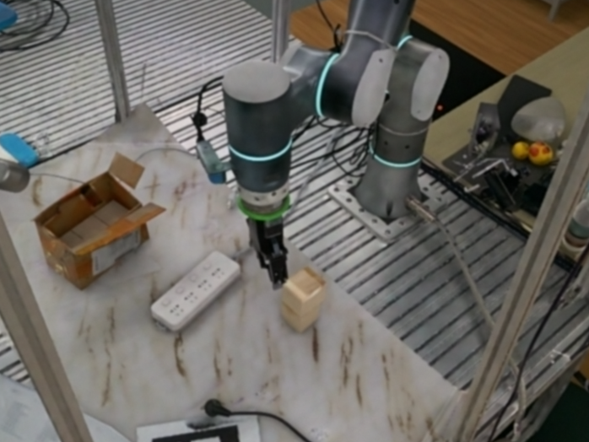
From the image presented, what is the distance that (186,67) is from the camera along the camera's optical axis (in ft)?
7.018

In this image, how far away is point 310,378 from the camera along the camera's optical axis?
135.6 centimetres

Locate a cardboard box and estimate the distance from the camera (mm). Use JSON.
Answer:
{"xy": [98, 251], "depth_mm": 1449}

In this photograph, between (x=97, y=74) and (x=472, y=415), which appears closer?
(x=472, y=415)

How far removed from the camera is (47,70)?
2099mm

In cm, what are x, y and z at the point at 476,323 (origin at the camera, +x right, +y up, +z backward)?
(39.1, -22.1, -146.1)

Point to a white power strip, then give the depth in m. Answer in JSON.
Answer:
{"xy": [173, 305], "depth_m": 1.429}

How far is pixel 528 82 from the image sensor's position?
211.1 cm

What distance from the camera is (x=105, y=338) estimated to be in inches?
55.23

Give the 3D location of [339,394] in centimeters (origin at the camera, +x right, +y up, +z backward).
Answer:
(8.8, -33.9, -133.4)

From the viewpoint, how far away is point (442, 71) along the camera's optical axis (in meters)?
1.389

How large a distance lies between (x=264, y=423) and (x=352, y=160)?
2.540 ft

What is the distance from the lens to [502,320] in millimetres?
960

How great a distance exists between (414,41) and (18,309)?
3.350ft

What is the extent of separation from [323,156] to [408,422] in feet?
1.771

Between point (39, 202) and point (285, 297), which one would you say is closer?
point (285, 297)

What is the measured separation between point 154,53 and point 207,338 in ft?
3.671

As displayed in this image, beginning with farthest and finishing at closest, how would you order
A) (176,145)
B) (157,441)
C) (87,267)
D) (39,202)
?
1. (176,145)
2. (39,202)
3. (87,267)
4. (157,441)

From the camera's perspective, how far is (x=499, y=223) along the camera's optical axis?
166.3 centimetres
